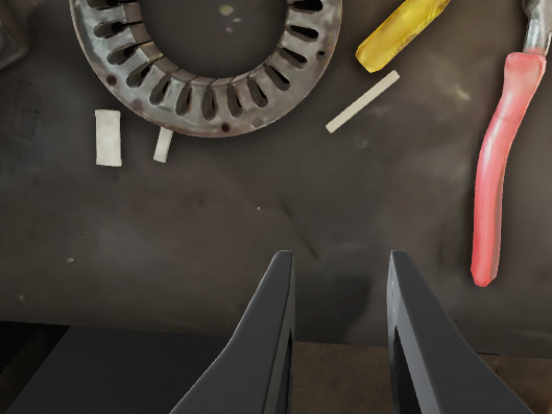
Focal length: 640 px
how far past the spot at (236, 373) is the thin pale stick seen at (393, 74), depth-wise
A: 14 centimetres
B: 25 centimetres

B

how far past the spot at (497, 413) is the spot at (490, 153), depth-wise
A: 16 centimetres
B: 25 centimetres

B

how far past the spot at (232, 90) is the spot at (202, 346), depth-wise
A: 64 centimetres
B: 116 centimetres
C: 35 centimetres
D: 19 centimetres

A

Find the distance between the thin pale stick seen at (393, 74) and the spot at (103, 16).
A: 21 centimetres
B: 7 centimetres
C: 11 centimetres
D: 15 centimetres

D

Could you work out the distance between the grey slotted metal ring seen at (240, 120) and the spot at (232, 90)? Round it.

2 centimetres

